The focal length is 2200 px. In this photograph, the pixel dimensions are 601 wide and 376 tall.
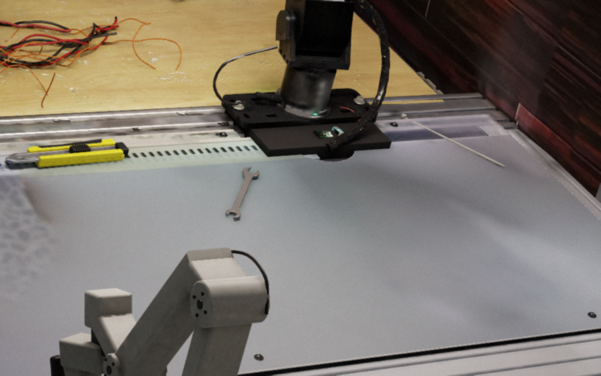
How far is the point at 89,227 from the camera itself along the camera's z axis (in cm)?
243.7

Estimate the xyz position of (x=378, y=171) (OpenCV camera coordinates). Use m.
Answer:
(0.096, -0.021, 2.711)

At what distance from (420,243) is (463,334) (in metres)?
0.182

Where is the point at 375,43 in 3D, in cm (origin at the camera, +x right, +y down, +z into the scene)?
(10.3, -19.9, 303.4)

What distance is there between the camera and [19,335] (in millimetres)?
2229

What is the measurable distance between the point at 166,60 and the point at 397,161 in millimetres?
336

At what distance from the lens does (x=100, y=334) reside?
1.937 m

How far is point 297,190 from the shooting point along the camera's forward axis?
2.622m

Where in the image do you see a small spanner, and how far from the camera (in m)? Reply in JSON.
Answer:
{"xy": [250, 175], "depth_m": 2.614}

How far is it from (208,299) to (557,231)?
1.027m

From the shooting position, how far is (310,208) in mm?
2593

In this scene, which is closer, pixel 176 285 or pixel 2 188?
pixel 176 285

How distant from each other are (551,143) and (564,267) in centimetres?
29.3

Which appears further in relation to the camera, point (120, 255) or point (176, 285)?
point (120, 255)

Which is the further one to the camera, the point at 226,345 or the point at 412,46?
the point at 412,46

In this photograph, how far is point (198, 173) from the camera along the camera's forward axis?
2600mm

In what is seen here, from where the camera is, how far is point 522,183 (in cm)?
277.7

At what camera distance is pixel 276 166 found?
2.659 metres
